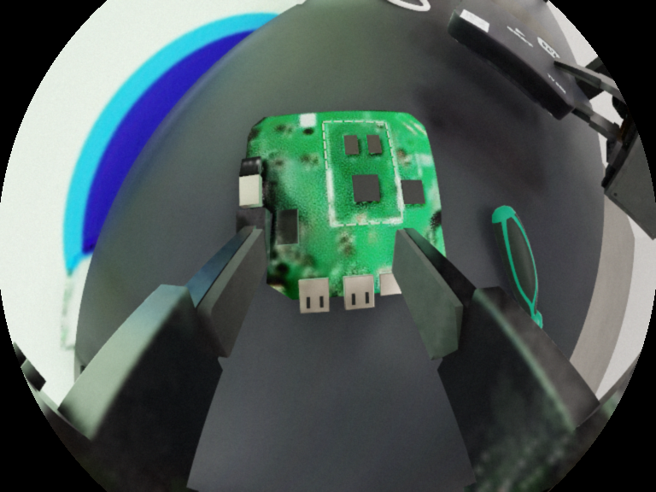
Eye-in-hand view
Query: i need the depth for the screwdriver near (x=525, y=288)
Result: 9.4 cm
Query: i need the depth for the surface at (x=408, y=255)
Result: 6.2 cm
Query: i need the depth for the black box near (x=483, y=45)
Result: 8.3 cm
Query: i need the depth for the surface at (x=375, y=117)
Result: 11.2 cm
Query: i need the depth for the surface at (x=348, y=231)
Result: 10.8 cm
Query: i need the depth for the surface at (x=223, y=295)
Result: 4.2 cm
